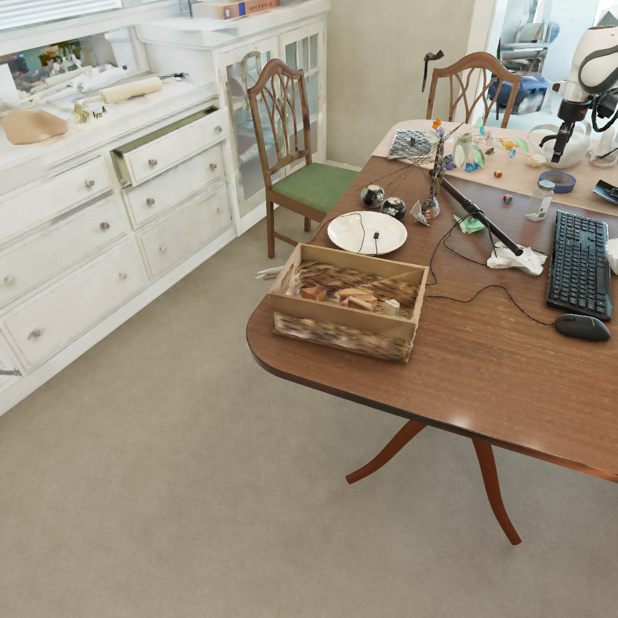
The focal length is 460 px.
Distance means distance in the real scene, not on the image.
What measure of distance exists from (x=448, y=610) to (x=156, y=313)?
1702mm

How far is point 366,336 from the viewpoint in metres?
0.928

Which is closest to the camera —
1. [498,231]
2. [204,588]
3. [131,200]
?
[498,231]

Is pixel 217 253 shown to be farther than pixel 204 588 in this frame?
Yes

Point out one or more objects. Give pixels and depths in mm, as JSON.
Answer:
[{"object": "wooden woven crate", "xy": [360, 332], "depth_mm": 927}, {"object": "blue tape roll", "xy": [559, 189], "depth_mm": 1465}, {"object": "chair", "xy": [323, 183], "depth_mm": 2301}, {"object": "white wooden furniture", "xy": [40, 337], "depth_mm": 1846}]

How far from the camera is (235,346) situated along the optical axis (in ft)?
6.780

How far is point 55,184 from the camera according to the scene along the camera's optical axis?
5.577ft

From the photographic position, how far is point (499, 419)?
83.6 centimetres

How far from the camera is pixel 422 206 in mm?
1388

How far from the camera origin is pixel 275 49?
2.498 metres

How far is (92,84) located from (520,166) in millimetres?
1796

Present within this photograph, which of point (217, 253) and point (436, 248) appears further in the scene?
point (217, 253)

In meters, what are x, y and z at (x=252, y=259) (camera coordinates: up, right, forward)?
(0.277, -0.318, 2.586)

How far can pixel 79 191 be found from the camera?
5.875ft

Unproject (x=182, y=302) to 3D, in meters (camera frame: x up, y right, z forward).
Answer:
(0.032, -0.636, 2.310)

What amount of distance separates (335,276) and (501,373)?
0.415m

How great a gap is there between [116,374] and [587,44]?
1.974 metres

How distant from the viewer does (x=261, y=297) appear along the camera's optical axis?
91.77 inches
